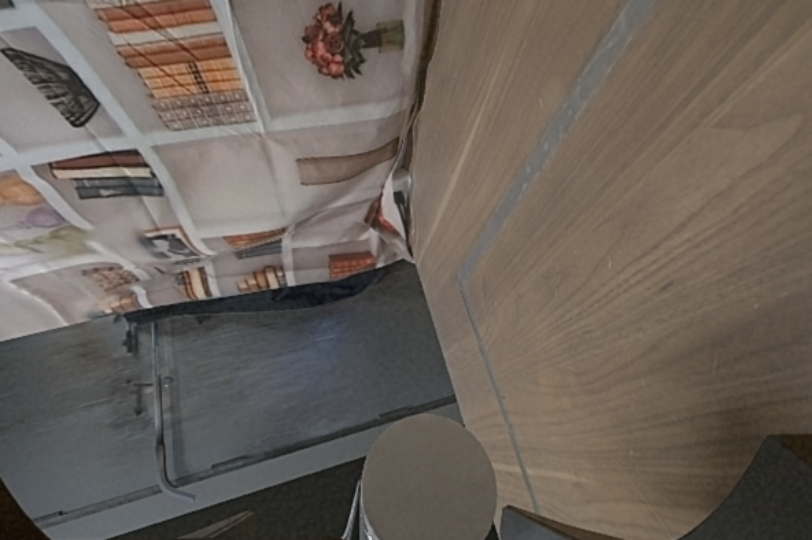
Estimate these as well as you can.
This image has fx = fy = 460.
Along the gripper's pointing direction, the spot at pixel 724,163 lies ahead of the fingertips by 10.1 centimeters.
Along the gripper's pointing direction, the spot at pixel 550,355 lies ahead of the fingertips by 25.5 centimeters.
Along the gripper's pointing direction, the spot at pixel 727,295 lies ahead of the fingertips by 9.4 centimeters.
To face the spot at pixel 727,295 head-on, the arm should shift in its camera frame up.
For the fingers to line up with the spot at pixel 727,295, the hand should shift 17.6 centimeters right.
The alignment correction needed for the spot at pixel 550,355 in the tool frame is 15.5 centimeters right and 11.7 centimeters down.
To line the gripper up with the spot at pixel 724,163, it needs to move 16.6 centimeters right.
